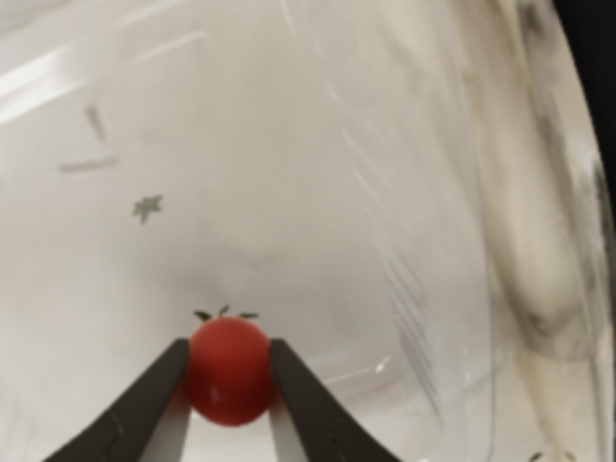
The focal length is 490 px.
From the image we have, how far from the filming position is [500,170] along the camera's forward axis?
4.39 inches

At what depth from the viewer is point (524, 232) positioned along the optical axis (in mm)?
122

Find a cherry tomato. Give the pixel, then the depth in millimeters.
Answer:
[240,377], 107 millimeters

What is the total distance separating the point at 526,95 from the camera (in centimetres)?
11.1

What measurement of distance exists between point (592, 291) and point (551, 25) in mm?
98

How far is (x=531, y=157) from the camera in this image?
11.2cm

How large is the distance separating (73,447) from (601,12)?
44.5cm

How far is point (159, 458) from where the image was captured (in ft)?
0.276

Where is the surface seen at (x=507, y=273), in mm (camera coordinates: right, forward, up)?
(60, 141, -14)

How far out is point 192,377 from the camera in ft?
0.355

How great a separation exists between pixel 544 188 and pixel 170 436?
0.348 ft

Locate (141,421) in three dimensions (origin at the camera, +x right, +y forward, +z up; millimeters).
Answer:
(-29, 81, -35)

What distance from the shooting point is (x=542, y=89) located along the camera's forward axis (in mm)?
118

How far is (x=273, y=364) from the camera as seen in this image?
0.107 metres
